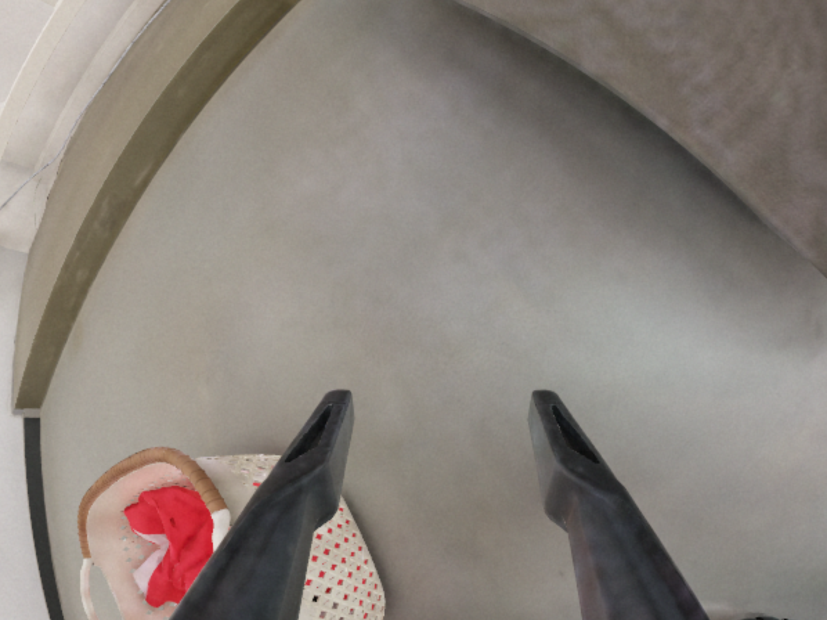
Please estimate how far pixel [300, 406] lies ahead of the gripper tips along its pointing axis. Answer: 213 millimeters
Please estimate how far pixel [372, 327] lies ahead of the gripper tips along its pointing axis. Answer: 231 millimeters
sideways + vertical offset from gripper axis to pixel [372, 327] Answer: 53 millimeters left, 123 millimeters down
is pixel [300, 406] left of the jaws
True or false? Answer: true
